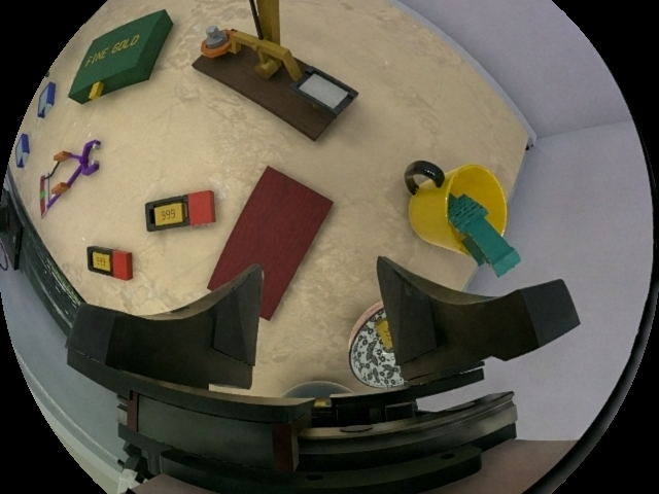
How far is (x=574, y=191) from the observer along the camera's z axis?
0.198m

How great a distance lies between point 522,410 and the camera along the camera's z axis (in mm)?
140

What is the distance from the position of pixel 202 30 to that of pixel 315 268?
398mm

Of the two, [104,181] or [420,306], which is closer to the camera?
[420,306]

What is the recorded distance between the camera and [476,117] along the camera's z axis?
0.893ft

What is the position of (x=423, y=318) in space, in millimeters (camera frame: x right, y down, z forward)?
(35, 27, 77)

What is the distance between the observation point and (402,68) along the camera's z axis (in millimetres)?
247

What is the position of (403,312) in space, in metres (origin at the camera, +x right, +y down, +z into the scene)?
(0.034, 0.031, 0.100)

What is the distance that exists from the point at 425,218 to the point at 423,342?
0.572ft

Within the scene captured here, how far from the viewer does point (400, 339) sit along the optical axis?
0.106 m

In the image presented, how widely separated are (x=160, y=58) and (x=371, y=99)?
1.071 feet

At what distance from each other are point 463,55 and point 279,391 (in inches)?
25.16

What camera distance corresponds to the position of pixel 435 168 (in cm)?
18.5

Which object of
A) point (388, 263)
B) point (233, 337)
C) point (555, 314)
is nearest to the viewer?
point (555, 314)

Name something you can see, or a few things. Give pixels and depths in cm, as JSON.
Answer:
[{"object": "balance", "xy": [265, 83], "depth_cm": 21.3}, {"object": "case", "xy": [146, 63], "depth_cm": 17.1}, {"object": "tray", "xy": [198, 213], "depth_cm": 22.1}]

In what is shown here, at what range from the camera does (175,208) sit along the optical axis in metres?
0.216

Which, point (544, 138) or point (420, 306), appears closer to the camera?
point (420, 306)

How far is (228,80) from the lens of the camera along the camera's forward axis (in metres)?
0.205
